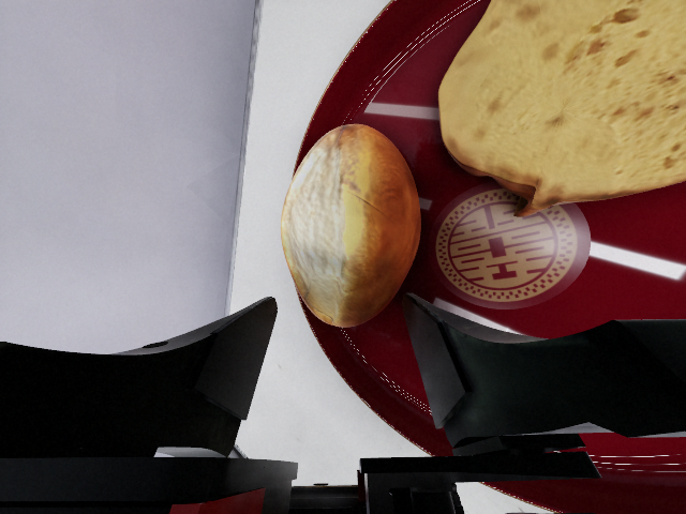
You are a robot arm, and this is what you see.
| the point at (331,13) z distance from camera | 16.3 cm. |
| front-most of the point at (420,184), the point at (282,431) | The point at (420,184). |
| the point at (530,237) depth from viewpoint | 12.3 cm. |
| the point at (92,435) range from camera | 4.4 cm. |
